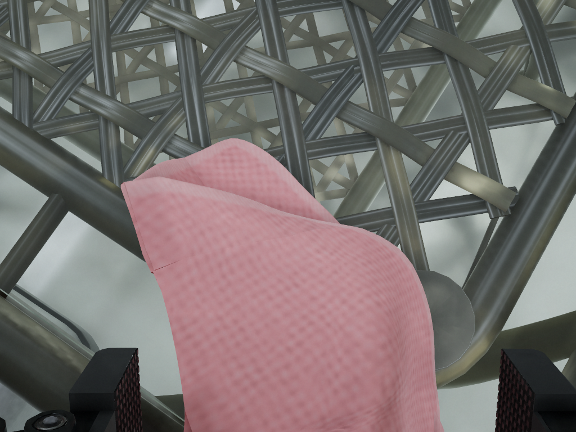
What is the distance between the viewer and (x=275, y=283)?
0.155 m

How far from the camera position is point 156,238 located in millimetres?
159

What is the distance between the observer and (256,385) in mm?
141

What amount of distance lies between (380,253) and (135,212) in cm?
6.3

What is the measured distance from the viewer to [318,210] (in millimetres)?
203

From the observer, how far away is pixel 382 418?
137 millimetres

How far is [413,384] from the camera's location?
0.169 metres

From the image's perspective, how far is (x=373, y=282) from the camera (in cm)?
16.1

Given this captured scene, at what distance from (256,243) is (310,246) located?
0.014 metres

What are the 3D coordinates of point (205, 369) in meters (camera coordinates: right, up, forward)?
(-0.018, -0.033, 0.146)

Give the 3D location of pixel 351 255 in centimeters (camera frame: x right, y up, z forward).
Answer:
(1.6, -1.0, 16.8)

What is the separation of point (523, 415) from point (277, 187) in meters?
0.105

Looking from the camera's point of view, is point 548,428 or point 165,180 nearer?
point 548,428

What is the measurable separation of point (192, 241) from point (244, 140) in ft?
0.194

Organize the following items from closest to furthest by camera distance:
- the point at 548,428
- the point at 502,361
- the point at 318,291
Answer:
the point at 548,428 < the point at 502,361 < the point at 318,291

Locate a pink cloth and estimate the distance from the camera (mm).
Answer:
[241, 230], 164 mm

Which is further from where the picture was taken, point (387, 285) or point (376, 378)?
point (387, 285)

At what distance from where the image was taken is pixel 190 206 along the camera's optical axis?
0.163m
